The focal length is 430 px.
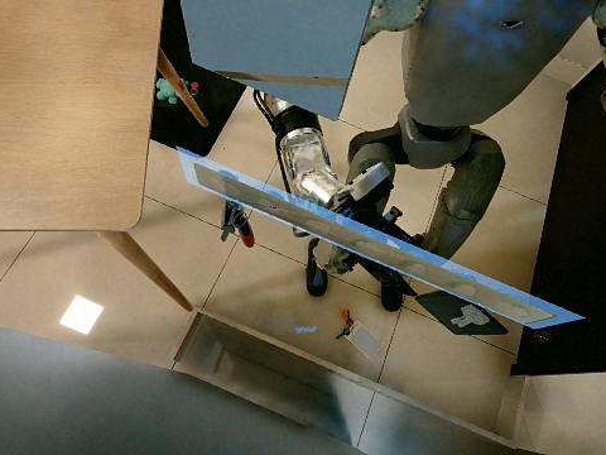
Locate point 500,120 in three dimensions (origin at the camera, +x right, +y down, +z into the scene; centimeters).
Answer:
(82.4, -44.5, 176.5)

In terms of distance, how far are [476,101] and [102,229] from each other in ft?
1.993

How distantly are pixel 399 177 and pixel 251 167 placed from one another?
559 millimetres

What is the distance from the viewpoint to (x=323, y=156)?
55.1 cm

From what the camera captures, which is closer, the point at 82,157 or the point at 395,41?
the point at 82,157

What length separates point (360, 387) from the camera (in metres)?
1.333

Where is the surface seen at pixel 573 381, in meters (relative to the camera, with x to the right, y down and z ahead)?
(0.712, 0.403, 1.111)

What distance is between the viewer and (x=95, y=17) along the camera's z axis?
79.3 cm

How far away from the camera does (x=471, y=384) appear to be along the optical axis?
137.0 centimetres

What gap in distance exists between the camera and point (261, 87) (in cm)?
22.7

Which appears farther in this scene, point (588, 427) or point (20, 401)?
point (588, 427)

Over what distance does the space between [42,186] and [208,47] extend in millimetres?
576

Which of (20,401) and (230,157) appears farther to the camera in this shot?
(230,157)

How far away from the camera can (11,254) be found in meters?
1.369

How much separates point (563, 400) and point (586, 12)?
39.31 inches

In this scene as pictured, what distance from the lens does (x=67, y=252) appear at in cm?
139.0

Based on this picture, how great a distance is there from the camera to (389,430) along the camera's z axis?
1.297m
